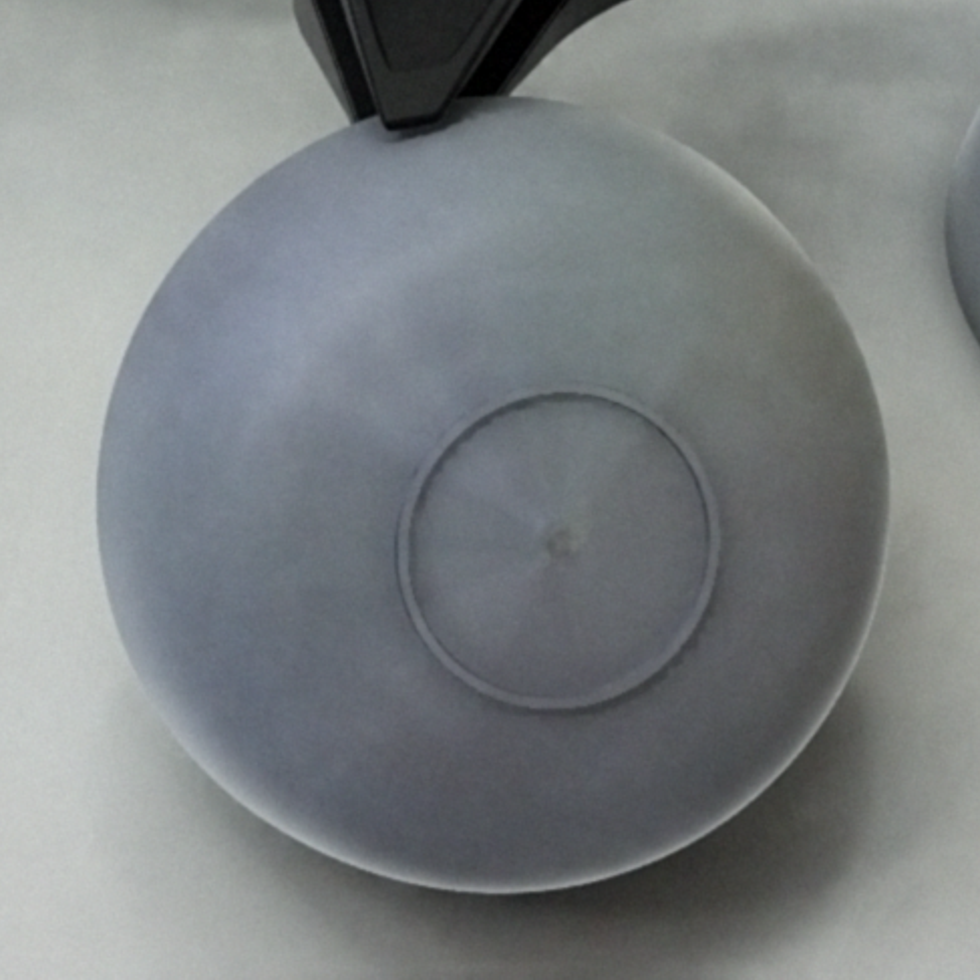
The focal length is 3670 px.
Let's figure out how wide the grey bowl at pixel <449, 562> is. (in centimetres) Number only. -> 16.2
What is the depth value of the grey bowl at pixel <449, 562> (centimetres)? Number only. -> 72.1
